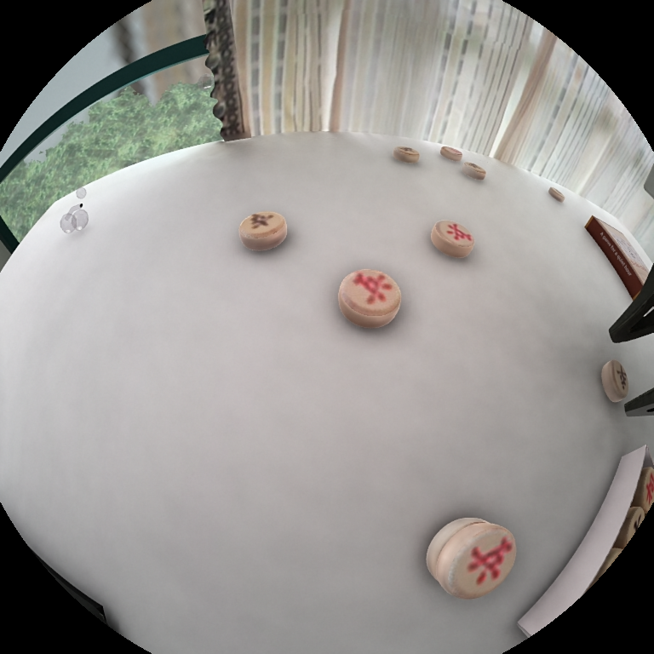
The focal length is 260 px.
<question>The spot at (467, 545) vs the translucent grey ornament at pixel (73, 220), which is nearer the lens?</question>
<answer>It's the spot at (467, 545).</answer>
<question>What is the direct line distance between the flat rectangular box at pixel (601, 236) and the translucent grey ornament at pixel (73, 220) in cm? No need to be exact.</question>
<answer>Best guess: 57 centimeters.</answer>
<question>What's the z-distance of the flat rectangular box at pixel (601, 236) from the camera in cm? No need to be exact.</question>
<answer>Looks like 16 centimeters.</answer>
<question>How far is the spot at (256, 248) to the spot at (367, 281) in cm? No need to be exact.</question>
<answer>The distance is about 6 centimeters.</answer>
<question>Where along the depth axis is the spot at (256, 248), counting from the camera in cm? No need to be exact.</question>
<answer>It's 13 centimeters away.</answer>
